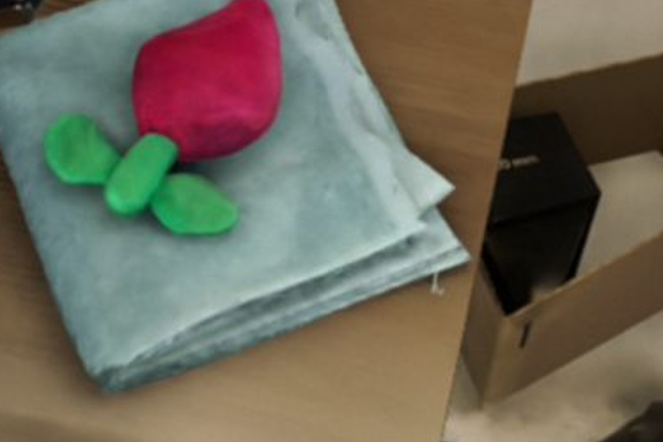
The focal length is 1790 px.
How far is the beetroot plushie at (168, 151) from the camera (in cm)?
74.8
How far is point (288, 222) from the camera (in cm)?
74.3
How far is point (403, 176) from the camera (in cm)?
76.0
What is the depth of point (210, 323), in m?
0.727
